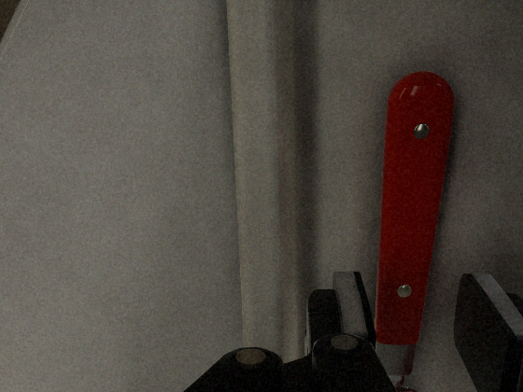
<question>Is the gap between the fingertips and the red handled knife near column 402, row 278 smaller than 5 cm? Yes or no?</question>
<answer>Yes</answer>
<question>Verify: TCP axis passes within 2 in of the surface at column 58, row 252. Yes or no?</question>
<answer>No</answer>
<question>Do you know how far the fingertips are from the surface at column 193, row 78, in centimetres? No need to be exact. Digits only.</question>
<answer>9</answer>
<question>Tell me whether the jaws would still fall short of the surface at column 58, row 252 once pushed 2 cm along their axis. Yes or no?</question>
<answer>Yes</answer>
